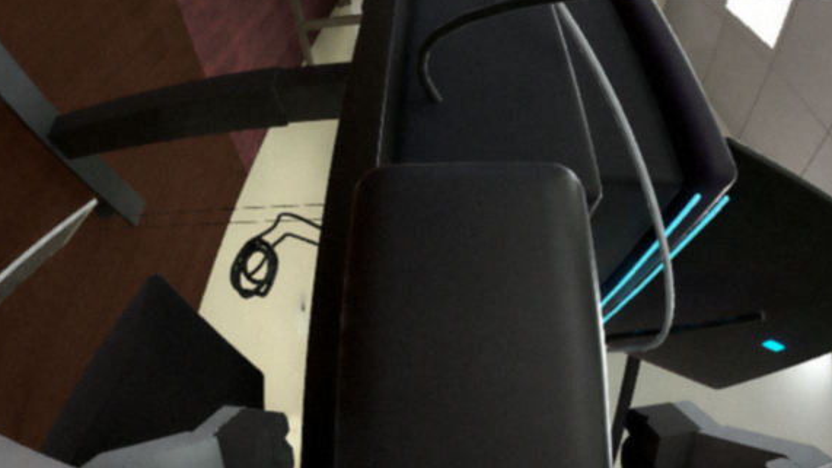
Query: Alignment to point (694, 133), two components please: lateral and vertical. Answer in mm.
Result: right by 121 millimeters and up by 95 millimeters
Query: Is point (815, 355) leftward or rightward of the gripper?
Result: right
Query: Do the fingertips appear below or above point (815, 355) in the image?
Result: below
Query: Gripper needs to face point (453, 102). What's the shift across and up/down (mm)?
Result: left by 1 millimeter and up by 95 millimeters
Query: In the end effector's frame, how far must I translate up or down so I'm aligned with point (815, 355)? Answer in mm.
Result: down by 71 millimeters
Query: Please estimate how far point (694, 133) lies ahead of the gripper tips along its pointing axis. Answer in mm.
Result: 110 millimeters
